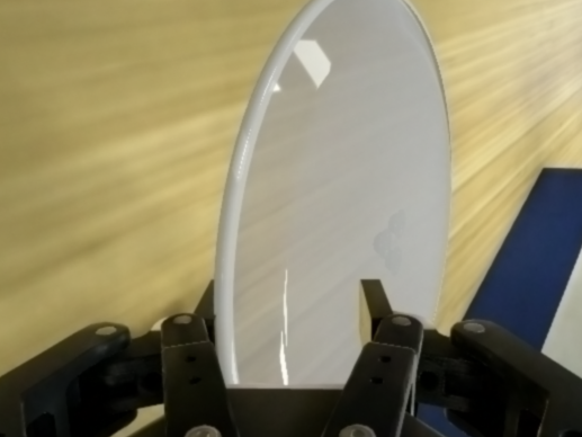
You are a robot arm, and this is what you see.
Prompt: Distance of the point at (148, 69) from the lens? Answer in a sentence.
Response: It's about 163 millimetres away.

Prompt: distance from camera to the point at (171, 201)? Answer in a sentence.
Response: The depth is 176 millimetres.

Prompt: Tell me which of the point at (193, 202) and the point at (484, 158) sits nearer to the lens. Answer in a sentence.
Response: I'd say the point at (193, 202).

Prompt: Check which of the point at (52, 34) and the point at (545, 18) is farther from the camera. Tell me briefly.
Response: Looks like the point at (545, 18).

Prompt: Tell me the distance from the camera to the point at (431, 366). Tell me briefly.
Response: About 124 millimetres.

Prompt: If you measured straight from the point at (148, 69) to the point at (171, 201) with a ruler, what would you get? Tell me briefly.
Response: Close to 47 millimetres.

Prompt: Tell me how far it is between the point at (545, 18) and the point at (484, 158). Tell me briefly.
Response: Just about 191 millimetres.

